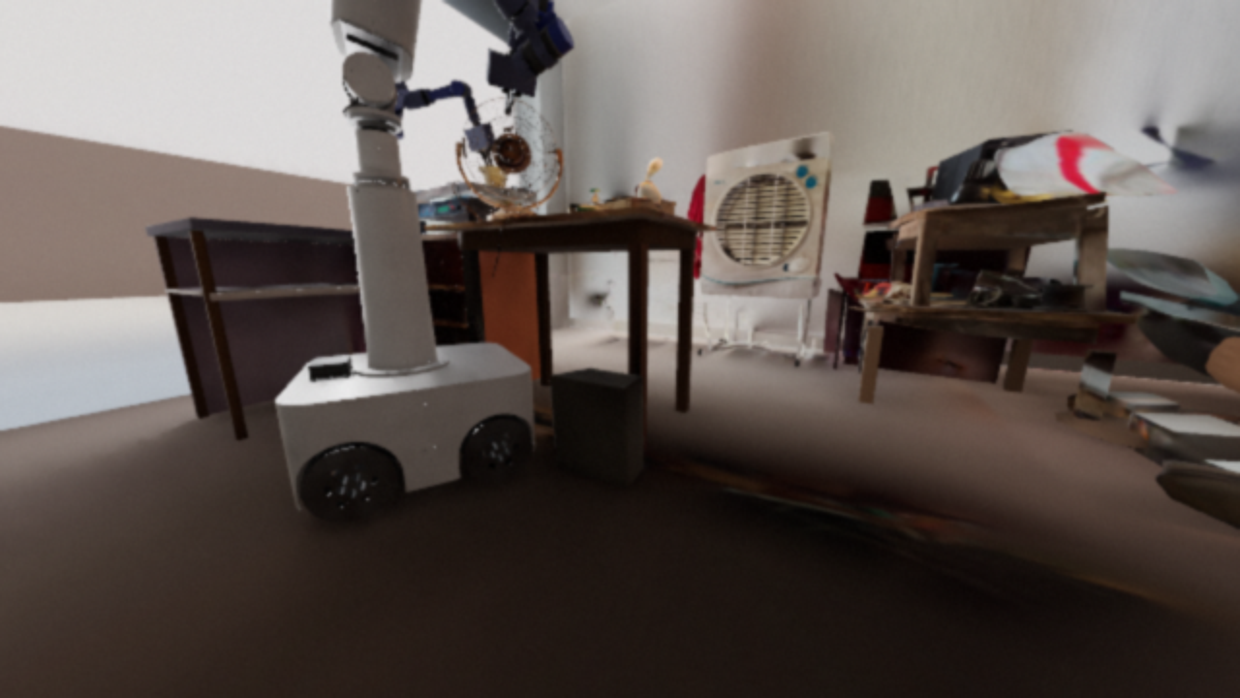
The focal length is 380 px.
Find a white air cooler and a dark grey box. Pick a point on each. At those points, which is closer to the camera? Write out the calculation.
White air cooler: at (783, 239), depth ≈ 231.0 cm
Dark grey box: at (601, 421), depth ≈ 106.2 cm
Compare the depths: 106.2 < 231.0
Closer to the camera: dark grey box
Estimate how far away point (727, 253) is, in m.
2.436
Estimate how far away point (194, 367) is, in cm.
155.4
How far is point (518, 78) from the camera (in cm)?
120.2
